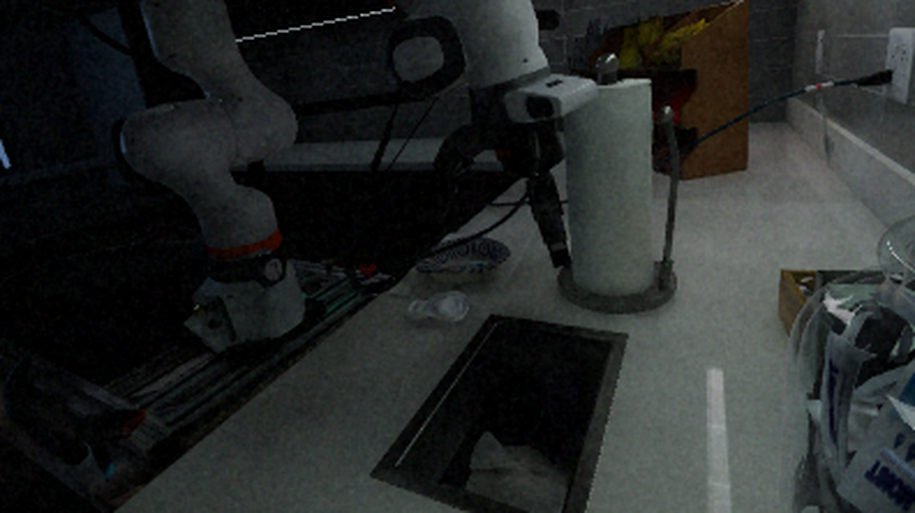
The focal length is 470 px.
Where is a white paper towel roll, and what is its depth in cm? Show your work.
Location: (618, 142)
Endpoints: (608, 86), (608, 295)
Size in pixels = 295 - 86 = 209 px
Real size ≈ 28.1 cm
Depth = focal length × real size / size in pixels = 470 × 28.1 / 209 = 63.2 cm
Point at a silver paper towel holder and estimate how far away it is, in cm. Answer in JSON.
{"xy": [594, 303], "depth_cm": 63.5}
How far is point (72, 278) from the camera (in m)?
0.85
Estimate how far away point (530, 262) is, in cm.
82.2
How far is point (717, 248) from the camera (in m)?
0.79
